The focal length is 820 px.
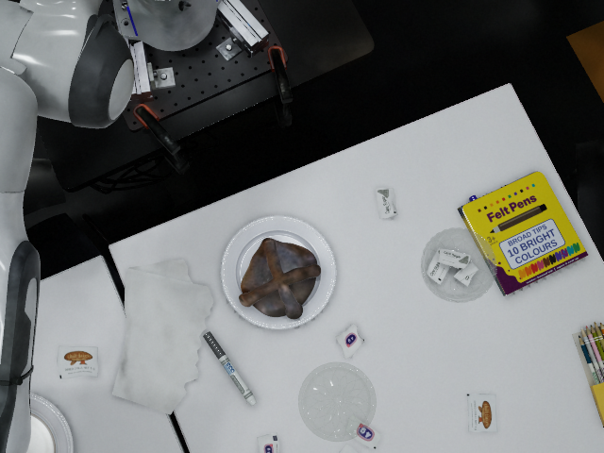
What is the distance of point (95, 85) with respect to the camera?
2.760ft

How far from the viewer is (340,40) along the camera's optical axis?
1466 mm

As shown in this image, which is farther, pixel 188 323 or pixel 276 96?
pixel 276 96

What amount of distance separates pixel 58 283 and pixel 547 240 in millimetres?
815

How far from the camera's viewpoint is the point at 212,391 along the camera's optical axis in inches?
51.96

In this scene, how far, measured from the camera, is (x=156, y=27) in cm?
132.4

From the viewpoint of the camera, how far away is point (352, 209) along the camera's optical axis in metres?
1.401

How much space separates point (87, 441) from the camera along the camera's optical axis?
4.244ft

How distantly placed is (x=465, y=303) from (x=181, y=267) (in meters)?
0.475

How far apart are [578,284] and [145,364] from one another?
72.9 centimetres

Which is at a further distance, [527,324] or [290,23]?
[290,23]

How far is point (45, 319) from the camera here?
1.335 metres

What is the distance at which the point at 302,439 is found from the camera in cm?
130.8

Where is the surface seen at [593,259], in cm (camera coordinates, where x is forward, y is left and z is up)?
(139.8, -49.5, -5.5)

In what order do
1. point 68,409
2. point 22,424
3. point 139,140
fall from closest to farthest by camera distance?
1. point 22,424
2. point 68,409
3. point 139,140

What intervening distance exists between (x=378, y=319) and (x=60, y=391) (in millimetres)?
524

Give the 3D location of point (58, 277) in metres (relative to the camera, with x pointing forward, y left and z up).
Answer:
(1.352, 0.399, -0.084)

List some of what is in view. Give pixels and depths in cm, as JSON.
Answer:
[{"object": "dark brown bread", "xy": [281, 263], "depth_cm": 134.2}, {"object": "clear round glassware", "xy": [346, 405], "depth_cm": 128.7}, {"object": "white plate", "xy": [232, 260], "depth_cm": 136.2}, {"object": "glass vessel", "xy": [464, 238], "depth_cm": 136.5}, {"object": "white napkin", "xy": [172, 340], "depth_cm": 133.4}]
